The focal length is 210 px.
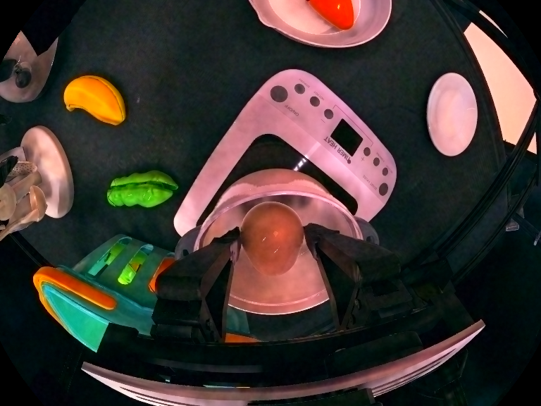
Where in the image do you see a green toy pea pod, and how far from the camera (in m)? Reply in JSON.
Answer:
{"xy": [123, 194], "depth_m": 0.168}

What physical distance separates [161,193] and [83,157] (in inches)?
4.98

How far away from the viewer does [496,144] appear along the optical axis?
0.596 feet

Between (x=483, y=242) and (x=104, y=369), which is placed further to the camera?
(x=483, y=242)

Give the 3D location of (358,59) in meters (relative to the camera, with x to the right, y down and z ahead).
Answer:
(0.079, -0.129, 0.146)

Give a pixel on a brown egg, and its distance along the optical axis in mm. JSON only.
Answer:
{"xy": [268, 222], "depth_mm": 126}

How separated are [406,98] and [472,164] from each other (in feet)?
0.54

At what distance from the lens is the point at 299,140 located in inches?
5.88

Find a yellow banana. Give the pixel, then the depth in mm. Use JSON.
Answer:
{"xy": [86, 91], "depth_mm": 112}

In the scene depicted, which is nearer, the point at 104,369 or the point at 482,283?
the point at 104,369

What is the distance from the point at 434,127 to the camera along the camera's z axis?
0.553ft

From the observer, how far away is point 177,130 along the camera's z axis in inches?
6.74

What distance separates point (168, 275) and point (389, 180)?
0.19 meters

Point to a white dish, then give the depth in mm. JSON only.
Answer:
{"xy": [450, 99], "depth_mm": 155}

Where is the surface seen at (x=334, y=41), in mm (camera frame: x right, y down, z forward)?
(53, -135, 133)

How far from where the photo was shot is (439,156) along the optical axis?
0.19m

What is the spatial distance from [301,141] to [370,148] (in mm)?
65

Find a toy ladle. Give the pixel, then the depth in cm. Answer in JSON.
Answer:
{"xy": [36, 196], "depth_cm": 13.4}

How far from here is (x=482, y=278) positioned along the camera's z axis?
273mm

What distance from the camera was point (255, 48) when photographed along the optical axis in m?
0.14

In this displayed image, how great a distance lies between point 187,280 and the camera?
0.07 m

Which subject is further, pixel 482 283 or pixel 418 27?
pixel 482 283
